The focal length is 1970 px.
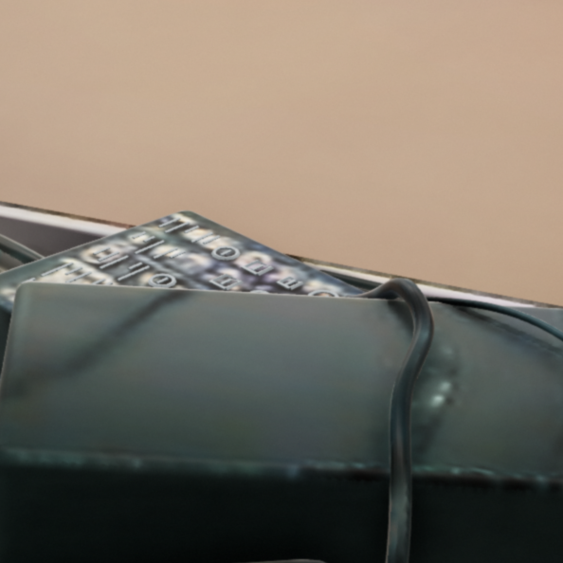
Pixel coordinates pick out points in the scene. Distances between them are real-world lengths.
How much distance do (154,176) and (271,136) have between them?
0.052 metres

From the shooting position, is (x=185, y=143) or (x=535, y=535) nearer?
(x=535, y=535)

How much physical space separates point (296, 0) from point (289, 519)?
1.293 feet

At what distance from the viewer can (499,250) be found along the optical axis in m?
0.615

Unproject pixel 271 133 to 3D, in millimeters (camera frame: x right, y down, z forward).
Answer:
(-3, -52, 692)

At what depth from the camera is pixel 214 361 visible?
0.488 metres

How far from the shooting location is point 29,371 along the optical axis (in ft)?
1.585

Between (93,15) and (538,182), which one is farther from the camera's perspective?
(93,15)

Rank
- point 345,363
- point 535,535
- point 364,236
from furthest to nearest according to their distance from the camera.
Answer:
point 364,236 > point 345,363 > point 535,535

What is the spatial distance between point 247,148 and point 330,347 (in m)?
0.197

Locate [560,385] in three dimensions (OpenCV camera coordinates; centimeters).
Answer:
(6.8, 2.5, 48.0)

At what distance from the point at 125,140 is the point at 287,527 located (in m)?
0.260

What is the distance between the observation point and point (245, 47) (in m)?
0.762

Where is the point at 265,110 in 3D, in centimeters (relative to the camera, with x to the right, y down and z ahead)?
(-0.6, -6.2, 70.9)

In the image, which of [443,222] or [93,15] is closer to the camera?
[443,222]

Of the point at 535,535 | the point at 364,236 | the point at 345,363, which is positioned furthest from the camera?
the point at 364,236

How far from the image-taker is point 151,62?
0.748 metres

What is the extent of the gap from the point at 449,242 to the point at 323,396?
157 mm

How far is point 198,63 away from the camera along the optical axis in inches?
29.40

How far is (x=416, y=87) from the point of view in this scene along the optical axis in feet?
2.391

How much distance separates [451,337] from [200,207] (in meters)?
0.161

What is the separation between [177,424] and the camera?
1.518 feet

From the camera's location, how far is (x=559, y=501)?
0.444 meters
